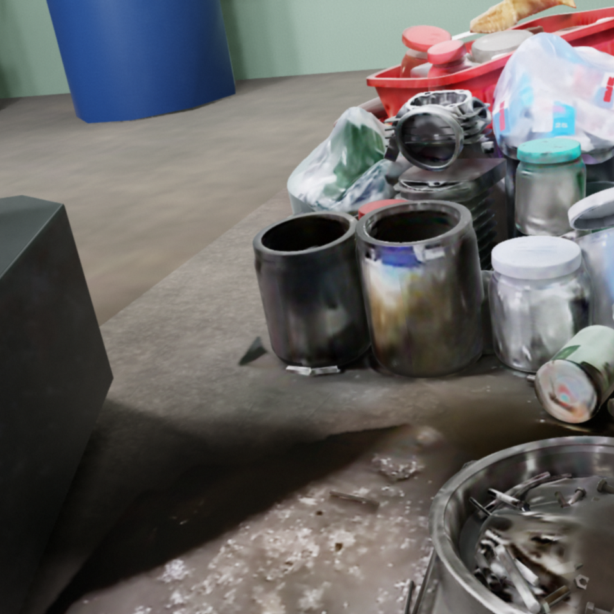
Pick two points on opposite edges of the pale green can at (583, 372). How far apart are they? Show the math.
Real span ≈ 6.2 cm
Opposite edges: (560, 349), (608, 397)
Apparent span = √((608 − 560)² + (397 − 349)²) = 68 px
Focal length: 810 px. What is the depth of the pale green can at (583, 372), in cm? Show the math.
Distance from the camera = focal length × real span ÷ apparent span = 810 × 6.2 ÷ 68 = 73.9 cm
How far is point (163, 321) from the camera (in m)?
1.15
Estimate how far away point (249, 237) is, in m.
1.42
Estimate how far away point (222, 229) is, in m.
1.48
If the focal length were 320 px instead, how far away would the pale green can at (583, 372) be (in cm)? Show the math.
Distance from the camera = focal length × real span ÷ apparent span = 320 × 6.2 ÷ 68 = 29.2 cm
